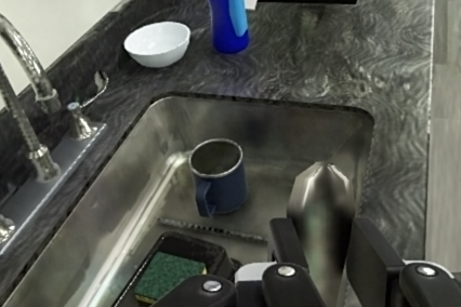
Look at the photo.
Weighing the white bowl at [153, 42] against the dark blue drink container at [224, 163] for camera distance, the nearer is the dark blue drink container.
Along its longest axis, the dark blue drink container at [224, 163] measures 12.6 centimeters.
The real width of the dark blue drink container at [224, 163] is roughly 8.7 centimeters.
